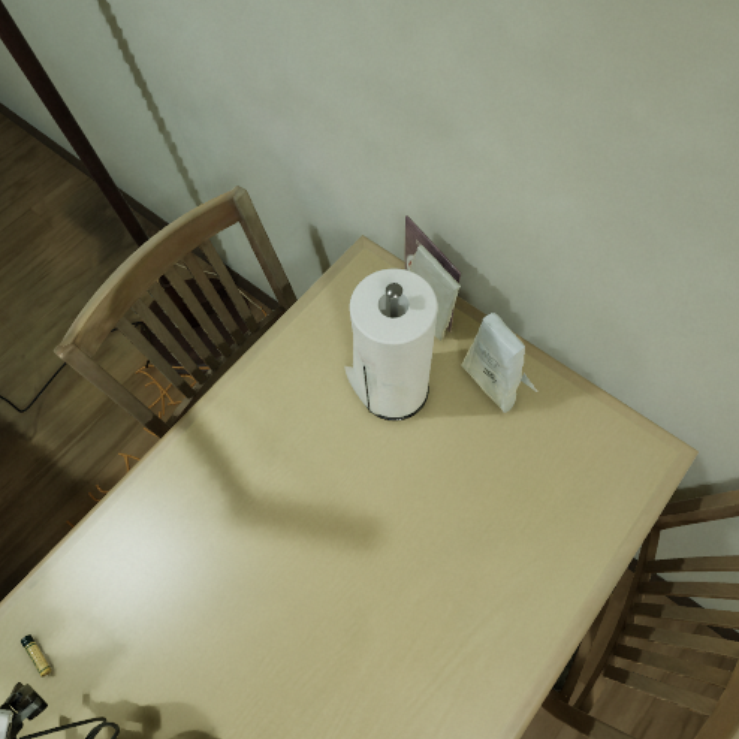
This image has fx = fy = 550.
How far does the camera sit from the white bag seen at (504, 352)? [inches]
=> 33.1 inches.
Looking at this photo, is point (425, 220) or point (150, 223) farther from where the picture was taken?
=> Point (150, 223).
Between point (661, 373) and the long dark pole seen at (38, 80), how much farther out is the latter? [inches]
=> 10.5 inches.
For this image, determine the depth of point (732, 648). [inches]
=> 30.9 inches.
